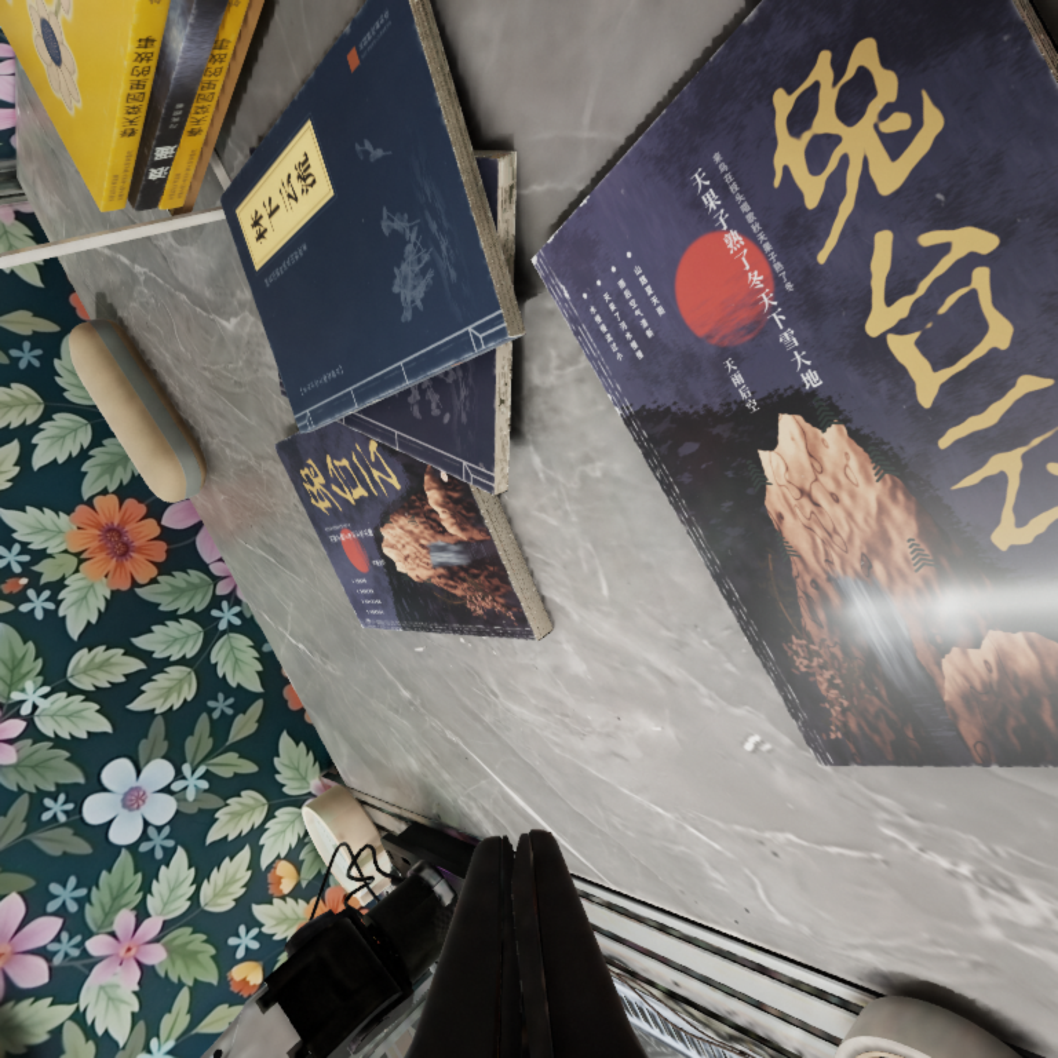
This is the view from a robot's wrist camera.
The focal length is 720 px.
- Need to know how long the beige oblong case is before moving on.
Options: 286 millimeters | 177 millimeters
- 177 millimeters
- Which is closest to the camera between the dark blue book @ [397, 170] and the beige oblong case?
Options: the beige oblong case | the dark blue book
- the dark blue book
